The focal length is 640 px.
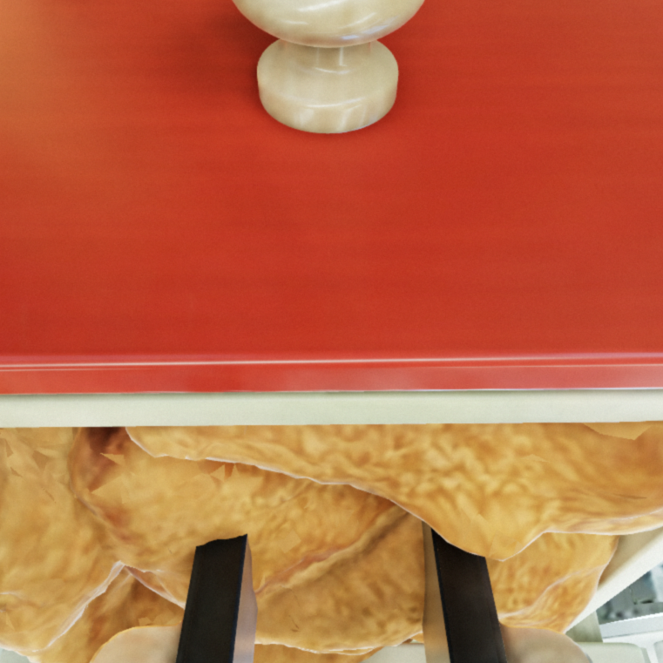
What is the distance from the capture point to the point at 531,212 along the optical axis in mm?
71

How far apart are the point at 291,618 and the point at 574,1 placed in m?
0.11

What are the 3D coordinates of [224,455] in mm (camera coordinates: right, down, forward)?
(-13, 15, 80)

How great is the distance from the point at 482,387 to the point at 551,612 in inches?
2.85

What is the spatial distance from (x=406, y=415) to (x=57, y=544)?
49 mm

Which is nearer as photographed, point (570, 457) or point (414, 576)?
point (570, 457)

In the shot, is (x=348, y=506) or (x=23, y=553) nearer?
(x=23, y=553)

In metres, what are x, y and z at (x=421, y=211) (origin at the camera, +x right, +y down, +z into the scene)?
(0.010, -0.013, 0.071)

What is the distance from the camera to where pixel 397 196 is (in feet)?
0.24

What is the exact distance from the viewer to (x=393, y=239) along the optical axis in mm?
68

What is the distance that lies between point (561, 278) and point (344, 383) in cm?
2.4

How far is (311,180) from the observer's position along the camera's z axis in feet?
0.24

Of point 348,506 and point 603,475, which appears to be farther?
point 348,506

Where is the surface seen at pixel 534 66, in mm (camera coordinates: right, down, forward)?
(28, -36, 88)

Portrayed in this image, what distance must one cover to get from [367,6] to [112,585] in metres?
0.10

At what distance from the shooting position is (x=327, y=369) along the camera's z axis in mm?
60

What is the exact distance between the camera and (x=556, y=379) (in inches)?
2.42

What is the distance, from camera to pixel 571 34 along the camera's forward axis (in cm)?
9.3

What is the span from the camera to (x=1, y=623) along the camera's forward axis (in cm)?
8.5

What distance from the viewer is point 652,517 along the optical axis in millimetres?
82
